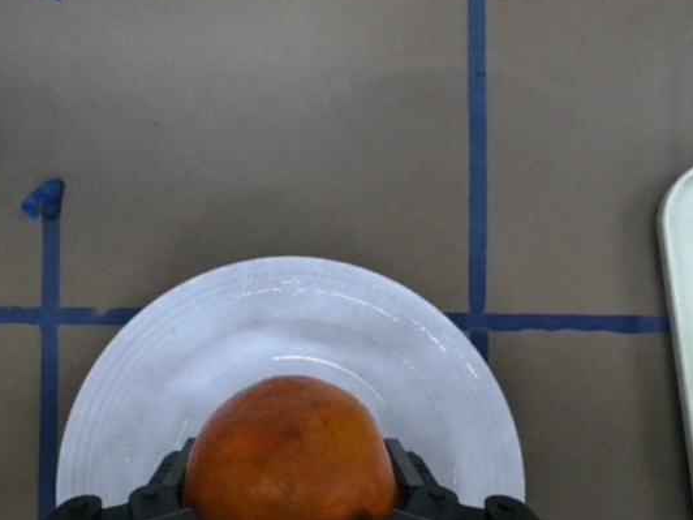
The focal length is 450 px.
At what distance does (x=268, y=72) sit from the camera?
0.798 feet

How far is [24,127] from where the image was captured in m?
0.23

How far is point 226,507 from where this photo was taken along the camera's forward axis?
127mm

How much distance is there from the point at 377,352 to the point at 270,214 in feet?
0.30

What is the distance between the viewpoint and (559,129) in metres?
0.26

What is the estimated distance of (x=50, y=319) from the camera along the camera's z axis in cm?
23.7

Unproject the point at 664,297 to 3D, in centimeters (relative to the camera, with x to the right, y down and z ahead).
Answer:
(17.4, 2.0, 27.2)

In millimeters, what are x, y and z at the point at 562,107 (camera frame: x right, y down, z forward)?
(119, -86, 261)

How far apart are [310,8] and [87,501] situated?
9.72 inches

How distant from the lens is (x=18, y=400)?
0.778 feet

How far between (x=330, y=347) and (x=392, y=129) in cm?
12.4

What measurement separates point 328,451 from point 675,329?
0.22 m

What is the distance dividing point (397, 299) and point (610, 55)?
0.19 m

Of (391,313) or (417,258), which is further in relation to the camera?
(417,258)

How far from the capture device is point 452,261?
25.9 cm

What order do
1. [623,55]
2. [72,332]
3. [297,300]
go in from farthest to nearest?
[623,55] → [72,332] → [297,300]

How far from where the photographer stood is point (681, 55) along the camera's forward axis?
267 mm

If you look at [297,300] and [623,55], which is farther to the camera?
[623,55]

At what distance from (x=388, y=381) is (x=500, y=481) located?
0.07 m

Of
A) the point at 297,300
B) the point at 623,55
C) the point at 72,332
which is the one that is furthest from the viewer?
the point at 623,55

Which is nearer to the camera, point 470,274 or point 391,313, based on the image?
point 391,313

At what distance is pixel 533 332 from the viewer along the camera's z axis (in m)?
0.27

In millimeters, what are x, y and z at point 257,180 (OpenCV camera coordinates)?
(-51, -45, 245)
